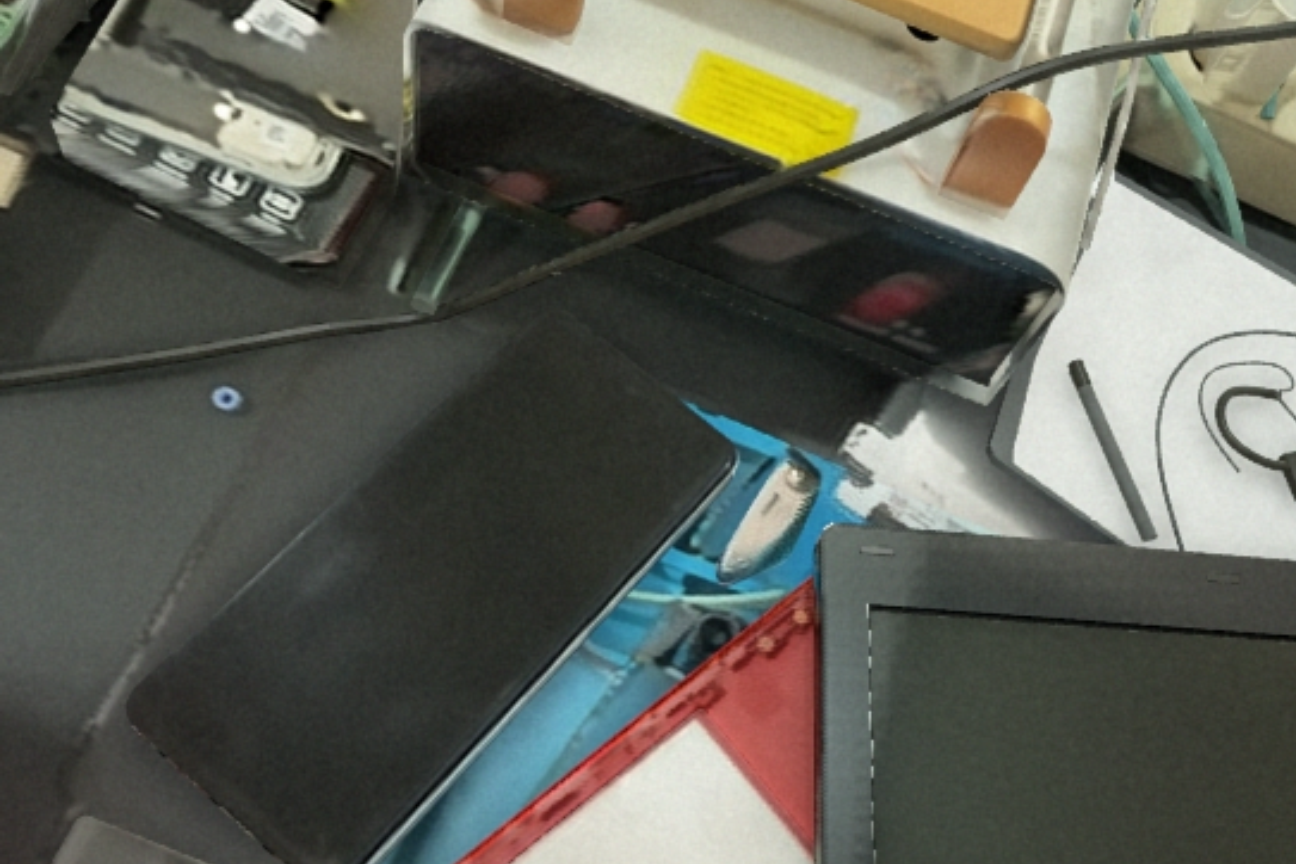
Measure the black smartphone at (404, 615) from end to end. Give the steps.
Real size ≈ 16.7 cm
Edges: (224, 812), (635, 365)
Apparent size = √((635 - 224)² + (812 - 365)²) = 607 px
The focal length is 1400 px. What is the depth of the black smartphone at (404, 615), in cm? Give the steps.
Depth = focal length × real size / apparent size = 1400 × 16.7 / 607 = 38.5 cm
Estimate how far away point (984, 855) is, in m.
0.365
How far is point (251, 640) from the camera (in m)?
0.363
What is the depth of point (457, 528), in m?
0.387
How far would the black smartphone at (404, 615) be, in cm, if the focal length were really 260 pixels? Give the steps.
Depth = focal length × real size / apparent size = 260 × 16.7 / 607 = 7.2 cm
